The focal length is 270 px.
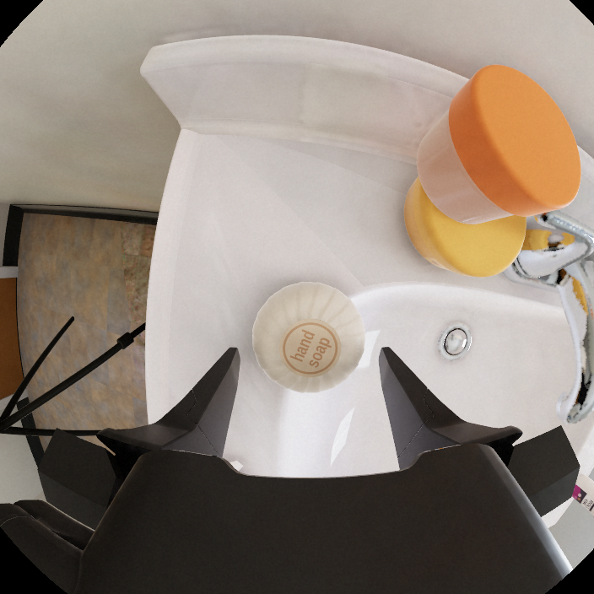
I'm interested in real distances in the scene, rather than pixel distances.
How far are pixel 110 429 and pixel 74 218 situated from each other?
1514mm

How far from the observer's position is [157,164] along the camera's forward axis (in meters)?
0.32

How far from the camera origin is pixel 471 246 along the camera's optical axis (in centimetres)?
11.1

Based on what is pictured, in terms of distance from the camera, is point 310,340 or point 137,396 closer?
point 310,340

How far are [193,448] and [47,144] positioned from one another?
41.2 cm

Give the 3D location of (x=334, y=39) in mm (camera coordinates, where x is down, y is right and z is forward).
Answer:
(-123, 17, 85)

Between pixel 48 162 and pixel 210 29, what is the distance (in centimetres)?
44.4

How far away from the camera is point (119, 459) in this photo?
0.226 feet

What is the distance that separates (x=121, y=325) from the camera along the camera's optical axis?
105.6cm

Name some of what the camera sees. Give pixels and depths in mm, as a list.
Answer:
- chrome faucet [585,390]: 92 mm
- white round soap [311,351]: 126 mm

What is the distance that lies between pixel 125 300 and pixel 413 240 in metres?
1.24

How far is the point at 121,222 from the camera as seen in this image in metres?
1.01

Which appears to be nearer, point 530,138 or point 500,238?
point 530,138

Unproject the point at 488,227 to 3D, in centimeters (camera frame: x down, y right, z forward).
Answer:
(-3.5, 9.8, 10.9)

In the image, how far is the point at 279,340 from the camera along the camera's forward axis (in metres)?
0.13

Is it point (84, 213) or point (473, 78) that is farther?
point (84, 213)

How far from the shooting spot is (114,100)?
140 mm

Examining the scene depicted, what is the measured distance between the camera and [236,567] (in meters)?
0.01
